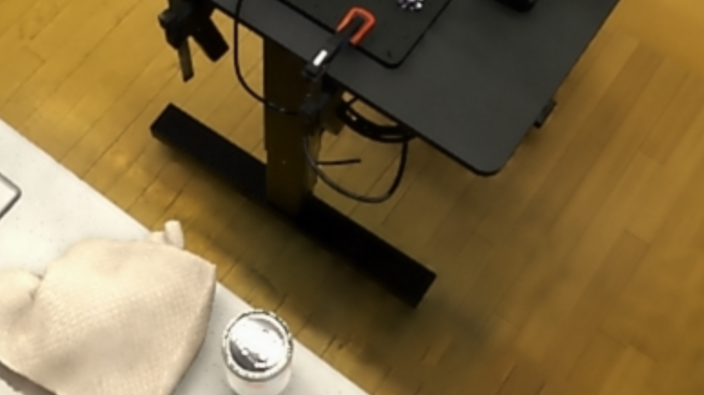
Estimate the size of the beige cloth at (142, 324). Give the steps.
True span ≈ 15.5 cm
Edges: (45, 265), (196, 356)
Span in the image = √((196 − 45)² + (356 − 265)²) = 176 px
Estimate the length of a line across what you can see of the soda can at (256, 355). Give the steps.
True span ≈ 5.3 cm
Edges: (223, 355), (292, 355)
Span in the image = 292 − 223 = 69 px
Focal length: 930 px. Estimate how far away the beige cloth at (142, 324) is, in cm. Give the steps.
Distance = focal length × true span ÷ span in the image = 930 × 15.5 ÷ 176 = 81.9 cm
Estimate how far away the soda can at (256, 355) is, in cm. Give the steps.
Distance = focal length × true span ÷ span in the image = 930 × 5.3 ÷ 69 = 71.4 cm
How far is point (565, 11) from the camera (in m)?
1.022
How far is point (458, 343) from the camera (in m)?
1.704
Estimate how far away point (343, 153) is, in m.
1.858
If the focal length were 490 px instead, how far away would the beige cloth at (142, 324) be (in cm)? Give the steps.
Distance = focal length × true span ÷ span in the image = 490 × 15.5 ÷ 176 = 43.2 cm
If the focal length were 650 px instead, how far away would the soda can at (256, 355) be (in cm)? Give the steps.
Distance = focal length × true span ÷ span in the image = 650 × 5.3 ÷ 69 = 49.9 cm
